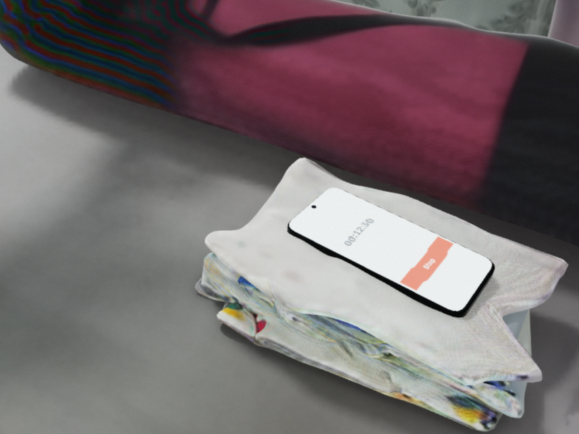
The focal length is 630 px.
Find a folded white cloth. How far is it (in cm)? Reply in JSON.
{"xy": [263, 253], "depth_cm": 49.0}
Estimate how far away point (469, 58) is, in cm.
57.0
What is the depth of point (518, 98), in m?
0.563
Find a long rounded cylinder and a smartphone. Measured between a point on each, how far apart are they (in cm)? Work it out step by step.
Long rounded cylinder: pixel (402, 81), depth ≈ 56.8 cm
Smartphone: pixel (398, 256), depth ≈ 48.9 cm
Gap across the image ≈ 15.7 cm
Depth gap = 56.8 - 48.9 = 7.9 cm
Distance = √(gap across the image² + depth gap²) = √(15.7² + 7.9²) = 17.6 cm
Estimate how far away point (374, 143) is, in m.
0.595
